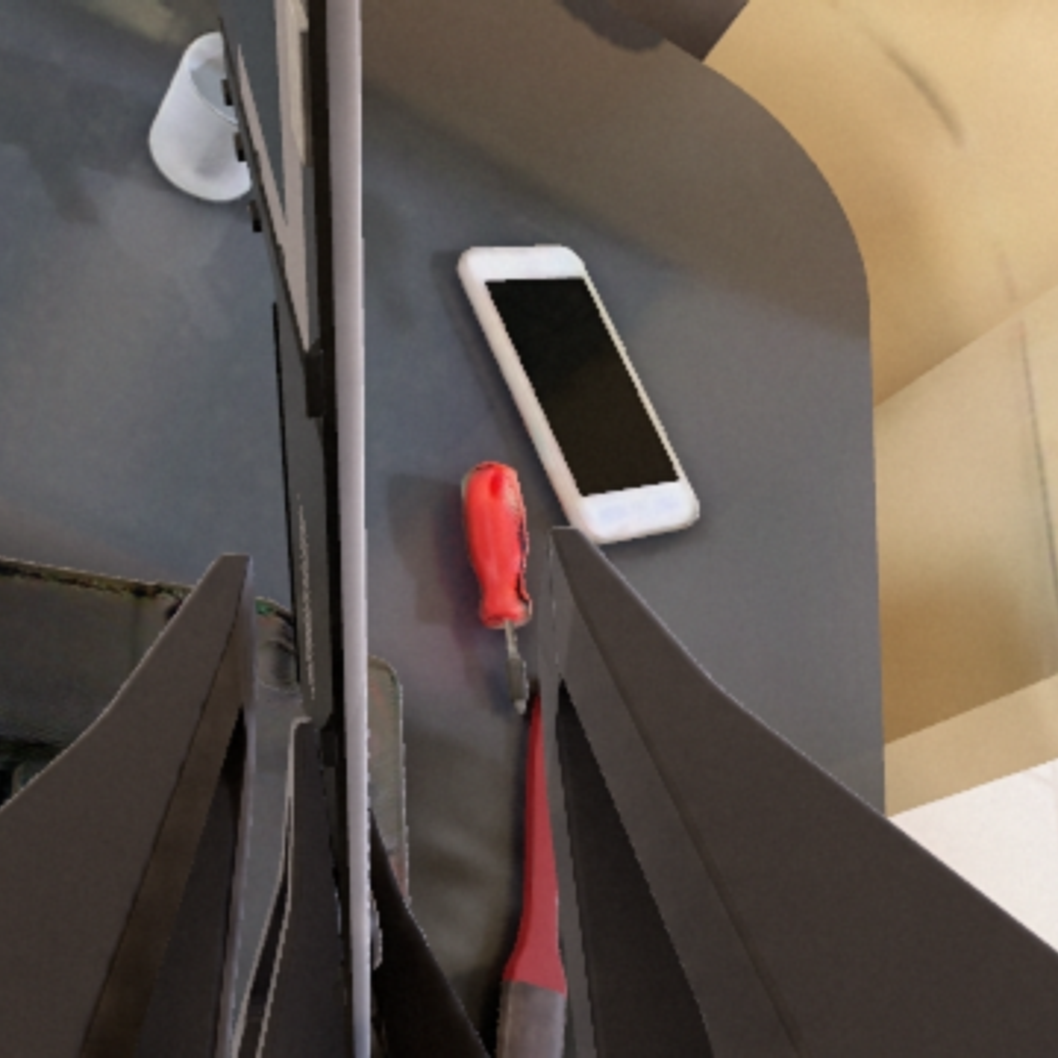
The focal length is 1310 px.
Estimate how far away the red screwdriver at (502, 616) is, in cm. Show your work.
Real span: about 9.4 cm
Edge pixels: (487, 461), (511, 701)
Span in the image = sqrt((511 - 487)^2 + (701 - 461)^2) = 241 px
Depth = focal length * real span / span in the image = 1310 * 9.4 / 241 = 51.1 cm
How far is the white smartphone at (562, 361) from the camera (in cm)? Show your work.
Real span: about 14.5 cm
Edge pixels: (509, 247), (643, 534)
Span in the image = sqrt((643 - 509)^2 + (534 - 247)^2) = 317 px
Depth = focal length * real span / span in the image = 1310 * 14.5 / 317 = 59.9 cm
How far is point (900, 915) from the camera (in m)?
0.070
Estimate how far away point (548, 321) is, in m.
0.586
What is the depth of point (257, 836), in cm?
37.7
